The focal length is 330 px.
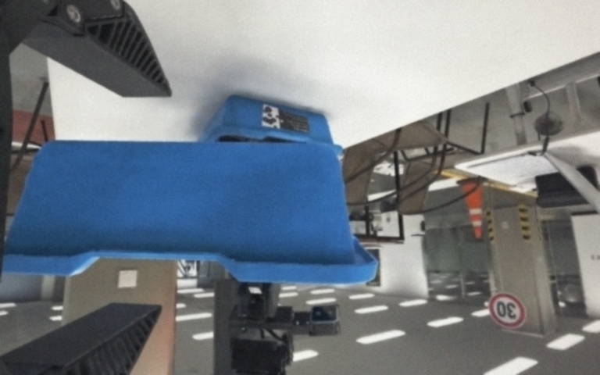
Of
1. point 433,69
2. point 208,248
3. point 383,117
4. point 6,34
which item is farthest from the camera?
point 383,117

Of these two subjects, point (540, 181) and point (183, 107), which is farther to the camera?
point (540, 181)

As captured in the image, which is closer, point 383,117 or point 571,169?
point 383,117

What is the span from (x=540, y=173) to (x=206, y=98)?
1339 mm

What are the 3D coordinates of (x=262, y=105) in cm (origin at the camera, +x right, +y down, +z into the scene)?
(-6.4, -13.7, 54.7)

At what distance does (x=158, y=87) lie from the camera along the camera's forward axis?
0.152 m

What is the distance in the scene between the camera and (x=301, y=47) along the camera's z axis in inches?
16.44

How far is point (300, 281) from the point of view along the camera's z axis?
16.5 cm

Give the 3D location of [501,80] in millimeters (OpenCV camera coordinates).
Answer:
(314, -166, 507)

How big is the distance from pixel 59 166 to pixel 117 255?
0.074 m

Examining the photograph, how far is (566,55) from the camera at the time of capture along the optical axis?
1.457 feet

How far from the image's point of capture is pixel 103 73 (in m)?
0.135

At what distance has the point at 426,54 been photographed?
1.431 ft

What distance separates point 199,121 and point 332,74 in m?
0.296

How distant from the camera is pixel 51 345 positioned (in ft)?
0.372

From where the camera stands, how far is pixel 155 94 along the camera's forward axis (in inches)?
6.29

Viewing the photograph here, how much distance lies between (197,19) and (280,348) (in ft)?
1.573
